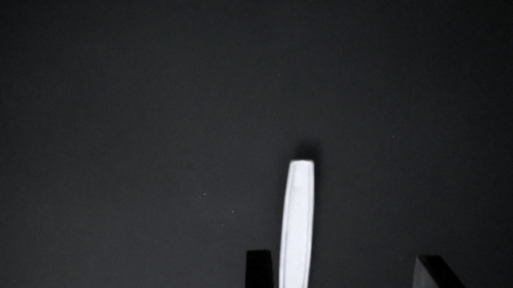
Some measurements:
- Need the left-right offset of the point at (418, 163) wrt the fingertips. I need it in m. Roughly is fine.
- My estimate is 0.04m to the right.
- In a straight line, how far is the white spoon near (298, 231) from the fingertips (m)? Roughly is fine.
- Something like 0.06m.
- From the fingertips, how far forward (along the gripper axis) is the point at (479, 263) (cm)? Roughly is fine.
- 7cm more.
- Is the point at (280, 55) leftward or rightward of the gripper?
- Pretty sure it's left.
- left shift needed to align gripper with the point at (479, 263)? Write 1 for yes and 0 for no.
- 0
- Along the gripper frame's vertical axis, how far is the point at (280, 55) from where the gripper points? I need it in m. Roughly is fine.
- Move 0.06m up.
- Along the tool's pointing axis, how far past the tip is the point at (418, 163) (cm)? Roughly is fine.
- 6cm forward.
